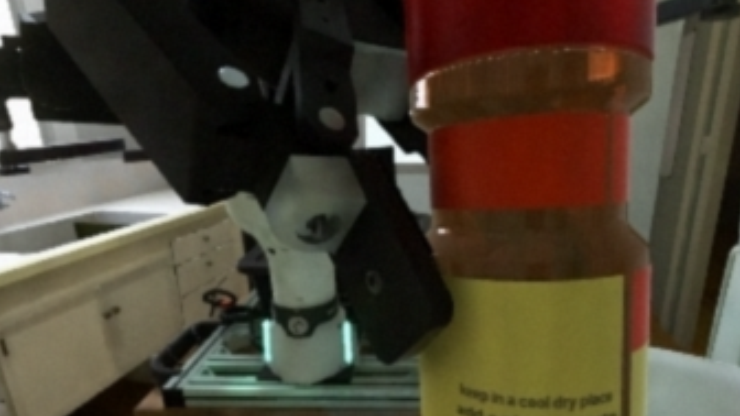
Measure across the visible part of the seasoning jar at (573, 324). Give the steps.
True size ≈ 3.4 cm
Endpoints: (449, 324), (649, 324)
Apparent size = 649 − 449 = 200 px
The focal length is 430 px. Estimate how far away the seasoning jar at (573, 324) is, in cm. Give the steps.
Distance from the camera = focal length × true size / apparent size = 430 × 3.4 / 200 = 7.3 cm
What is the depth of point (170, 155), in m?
0.082
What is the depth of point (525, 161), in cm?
6.8
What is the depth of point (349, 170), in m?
0.083
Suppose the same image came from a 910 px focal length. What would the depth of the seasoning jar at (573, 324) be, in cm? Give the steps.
Distance from the camera = focal length × true size / apparent size = 910 × 3.4 / 200 = 15.5 cm
